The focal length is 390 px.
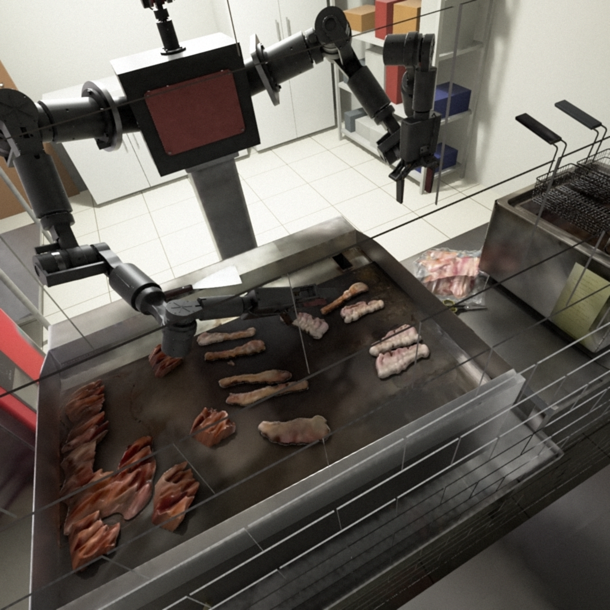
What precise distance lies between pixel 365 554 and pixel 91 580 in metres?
0.60

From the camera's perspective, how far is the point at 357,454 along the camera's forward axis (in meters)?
0.67

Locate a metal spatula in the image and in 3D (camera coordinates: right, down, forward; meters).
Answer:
[215, 279], at (-0.248, -0.069, 1.078)

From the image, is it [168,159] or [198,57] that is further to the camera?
[168,159]

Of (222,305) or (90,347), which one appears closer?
(222,305)

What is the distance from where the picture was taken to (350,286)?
1068 mm

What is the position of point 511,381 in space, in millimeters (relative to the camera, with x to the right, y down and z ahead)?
(386, 142, 730)

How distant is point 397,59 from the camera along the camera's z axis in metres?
0.86

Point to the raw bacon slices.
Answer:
(451, 270)

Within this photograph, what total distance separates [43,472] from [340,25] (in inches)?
47.63

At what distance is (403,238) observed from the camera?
2.75 meters

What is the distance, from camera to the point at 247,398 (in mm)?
855

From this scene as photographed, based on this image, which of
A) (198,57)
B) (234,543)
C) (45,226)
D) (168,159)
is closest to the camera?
(234,543)

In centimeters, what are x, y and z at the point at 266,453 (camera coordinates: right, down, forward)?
(-7.7, 29.5, 77.2)

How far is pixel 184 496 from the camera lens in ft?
2.36

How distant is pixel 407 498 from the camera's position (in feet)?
3.35

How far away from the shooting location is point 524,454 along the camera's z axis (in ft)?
3.47

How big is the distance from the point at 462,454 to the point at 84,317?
1005 mm

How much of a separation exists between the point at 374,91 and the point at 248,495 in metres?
1.08
